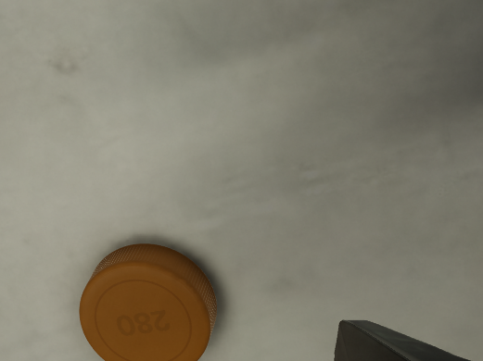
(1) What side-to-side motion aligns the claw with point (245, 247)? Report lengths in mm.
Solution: Right: 23 mm.
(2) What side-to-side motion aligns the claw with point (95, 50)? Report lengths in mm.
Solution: Left: 19 mm.
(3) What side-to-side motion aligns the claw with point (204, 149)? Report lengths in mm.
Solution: Right: 11 mm.
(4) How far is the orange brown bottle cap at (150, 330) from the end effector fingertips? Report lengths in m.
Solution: Roughly 0.090 m.
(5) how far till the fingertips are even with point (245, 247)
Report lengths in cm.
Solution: Roughly 6.6 cm.
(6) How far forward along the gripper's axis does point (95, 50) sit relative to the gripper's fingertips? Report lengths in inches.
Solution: Roughly 3.6 in.
